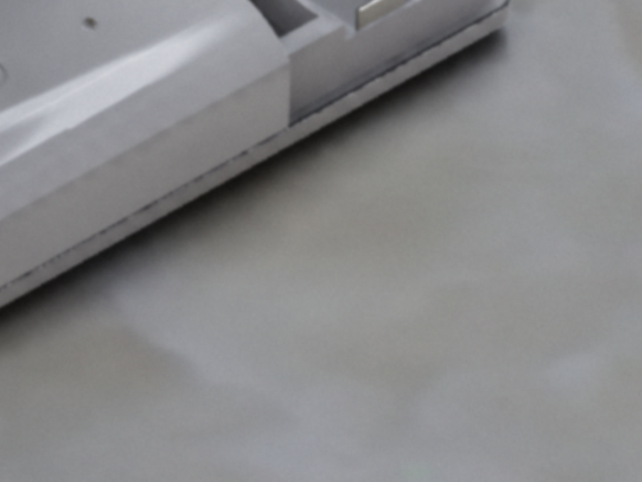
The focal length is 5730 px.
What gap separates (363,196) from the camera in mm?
581

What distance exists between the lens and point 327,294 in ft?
1.863

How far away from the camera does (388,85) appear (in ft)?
1.939

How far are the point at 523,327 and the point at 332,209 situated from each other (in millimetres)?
26

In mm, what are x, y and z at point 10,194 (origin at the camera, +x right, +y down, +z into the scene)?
(-30, -4, 555)

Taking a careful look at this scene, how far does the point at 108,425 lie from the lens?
1.806 ft

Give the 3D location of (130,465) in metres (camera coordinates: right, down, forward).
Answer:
(-0.018, 0.021, 0.546)

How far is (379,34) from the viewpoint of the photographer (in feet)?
1.931

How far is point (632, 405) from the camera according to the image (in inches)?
21.86

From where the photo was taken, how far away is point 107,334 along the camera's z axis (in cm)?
56.2

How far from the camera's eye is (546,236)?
57.6 centimetres

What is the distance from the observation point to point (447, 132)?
59.0 cm

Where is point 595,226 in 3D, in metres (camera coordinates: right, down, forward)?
(0.028, -0.001, 0.578)
